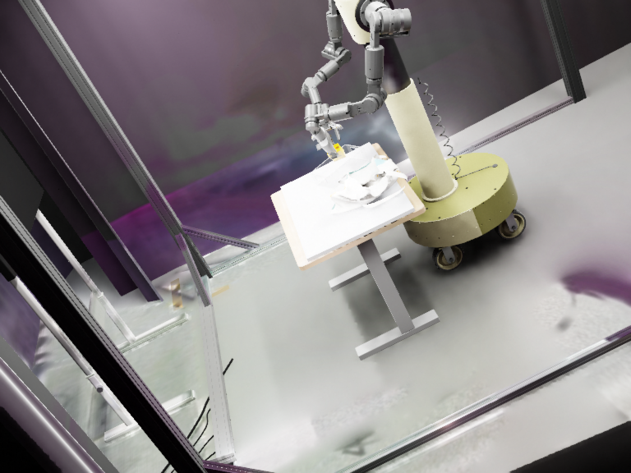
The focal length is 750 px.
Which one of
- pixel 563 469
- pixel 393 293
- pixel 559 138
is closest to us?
pixel 563 469

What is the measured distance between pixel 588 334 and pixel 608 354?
143 mm

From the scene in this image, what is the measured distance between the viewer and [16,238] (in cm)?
223.2

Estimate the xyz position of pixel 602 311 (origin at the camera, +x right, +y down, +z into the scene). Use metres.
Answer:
(1.201, 0.314, 3.123)

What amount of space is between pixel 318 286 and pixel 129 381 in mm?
1795

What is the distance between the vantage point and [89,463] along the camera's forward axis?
2772 millimetres

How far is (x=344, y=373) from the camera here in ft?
11.51

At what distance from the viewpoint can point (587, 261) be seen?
3.41m

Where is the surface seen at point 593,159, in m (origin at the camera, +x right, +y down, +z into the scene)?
(1.504, -0.415, 4.038)

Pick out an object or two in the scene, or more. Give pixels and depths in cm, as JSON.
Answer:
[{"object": "white tote bag", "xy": [363, 184], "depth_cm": 344.4}]

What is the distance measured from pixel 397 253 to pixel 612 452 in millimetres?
1728

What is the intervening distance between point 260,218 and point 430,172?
5.537 feet

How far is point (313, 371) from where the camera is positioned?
142.30 inches

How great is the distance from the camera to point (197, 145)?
185.34 inches

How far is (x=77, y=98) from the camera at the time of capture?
4.49 meters

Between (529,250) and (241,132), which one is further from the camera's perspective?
(241,132)

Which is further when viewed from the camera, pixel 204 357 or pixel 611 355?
pixel 204 357

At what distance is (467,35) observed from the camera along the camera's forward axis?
4683mm
